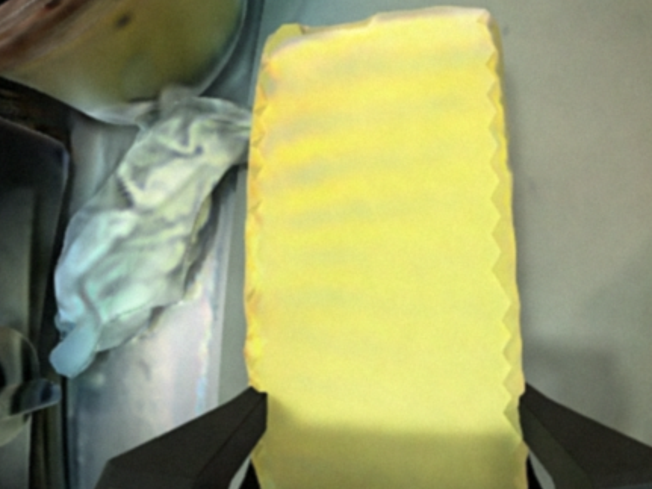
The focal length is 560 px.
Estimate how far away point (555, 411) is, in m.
0.115
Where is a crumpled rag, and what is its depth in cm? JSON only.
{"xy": [118, 294], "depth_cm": 20.3}
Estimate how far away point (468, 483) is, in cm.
11.9
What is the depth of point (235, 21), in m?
0.209
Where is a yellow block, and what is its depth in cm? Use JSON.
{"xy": [418, 345], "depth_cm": 12.5}
